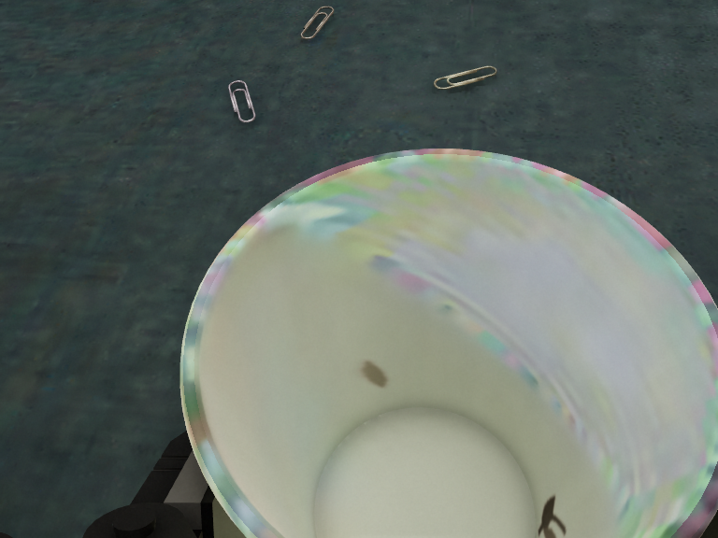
Give me the direct distance from the spot at pixel (x=513, y=110) to the spot at pixel (x=651, y=479).
a) 190 mm
b) 41 mm
c) 69 mm
d) 114 mm
Answer:
a
Is the spot at pixel (x=485, y=368) nearer the camera than the spot at pixel (x=667, y=374) is?
a) No
b) Yes
Answer:
a
Distance of the spot at pixel (x=459, y=256) relative to the spot at pixel (x=485, y=368)?
a) 74 mm
b) 35 mm
Answer:
b
Camera distance of the spot at pixel (x=305, y=35)?
a) 532 mm
b) 299 mm
Answer:
b
